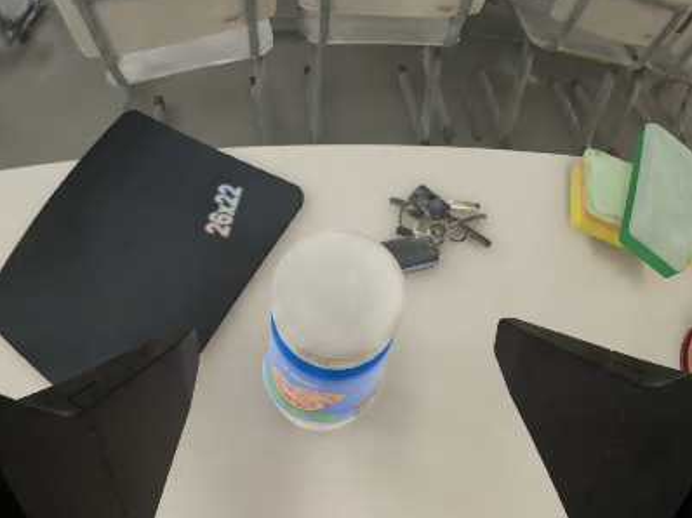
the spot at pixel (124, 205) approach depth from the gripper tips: 27.8 cm.
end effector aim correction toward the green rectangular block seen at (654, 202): 29.2 cm to the right; 1.6 cm up.
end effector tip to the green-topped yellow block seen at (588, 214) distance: 35.3 cm.
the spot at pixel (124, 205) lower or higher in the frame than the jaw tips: Higher.
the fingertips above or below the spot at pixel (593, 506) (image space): Above.
